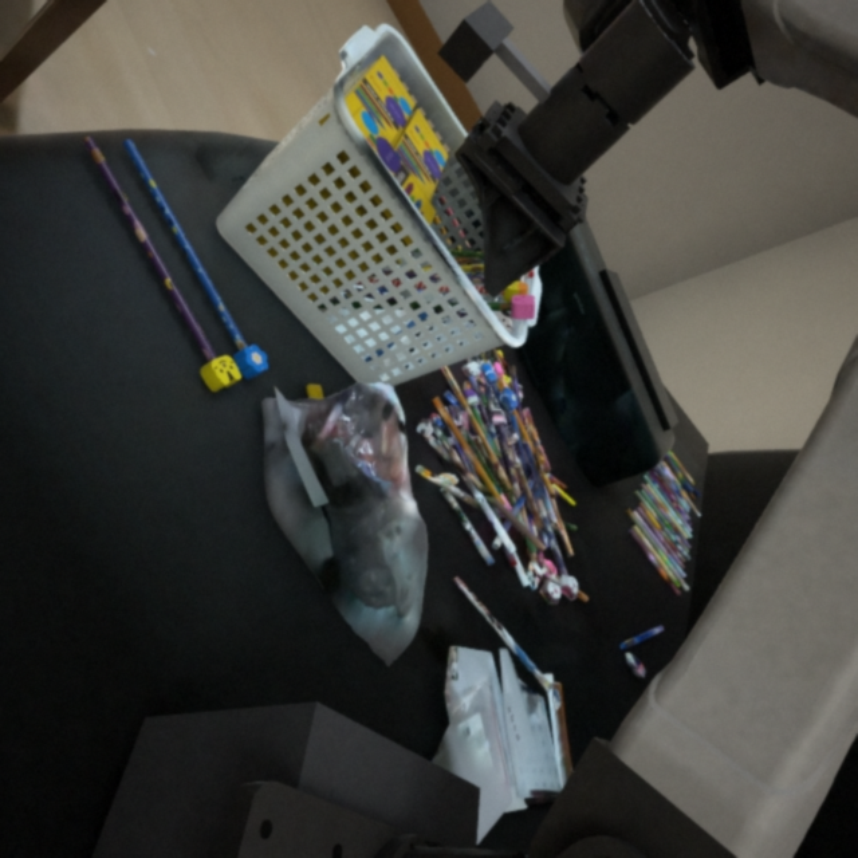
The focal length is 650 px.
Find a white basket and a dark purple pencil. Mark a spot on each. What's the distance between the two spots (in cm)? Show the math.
White basket: pixel (299, 156), depth ≈ 46.7 cm
Dark purple pencil: pixel (216, 370), depth ≈ 46.4 cm
Offset in the image plane ≈ 16.4 cm
Depth offset = 46.7 - 46.4 = 0.3 cm
Total distance = √(offset in the image plane² + depth offset²) = √(16.4² + 0.3²) = 16.4 cm
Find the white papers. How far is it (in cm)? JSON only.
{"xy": [511, 724], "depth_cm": 52.8}
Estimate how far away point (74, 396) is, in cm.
38.7
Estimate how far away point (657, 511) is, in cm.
105.2
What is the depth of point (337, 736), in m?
0.28
